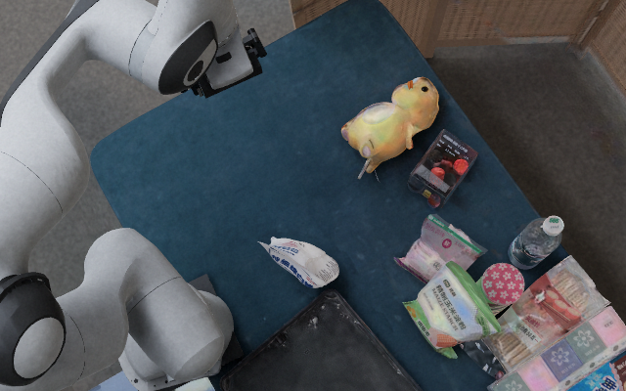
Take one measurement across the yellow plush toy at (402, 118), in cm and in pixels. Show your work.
Real span ≈ 19.7 cm
Endpoints: (357, 149), (438, 94)
Span in pixels = sqrt((438 - 357)^2 + (149 - 94)^2) = 98 px
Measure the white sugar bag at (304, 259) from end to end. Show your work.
Real span ≈ 12.5 cm
Endpoints: (277, 238), (330, 281)
Span in pixels = sqrt((330 - 277)^2 + (281 - 238)^2) = 68 px
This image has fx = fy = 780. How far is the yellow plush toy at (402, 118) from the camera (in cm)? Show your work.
Depth = focal length * real span / span in pixels = 780 * 19.7 / 98 = 156.8 cm
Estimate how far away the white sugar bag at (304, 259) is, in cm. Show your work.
Depth = focal length * real span / span in pixels = 780 * 12.5 / 68 = 143.4 cm
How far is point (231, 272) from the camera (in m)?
1.513
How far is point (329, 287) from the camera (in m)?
1.497
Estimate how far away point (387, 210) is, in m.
1.534
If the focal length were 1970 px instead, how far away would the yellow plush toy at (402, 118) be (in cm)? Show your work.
Depth = focal length * real span / span in pixels = 1970 * 19.7 / 98 = 396.0 cm
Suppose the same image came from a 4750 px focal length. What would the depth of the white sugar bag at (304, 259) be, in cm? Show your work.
Depth = focal length * real span / span in pixels = 4750 * 12.5 / 68 = 873.2 cm
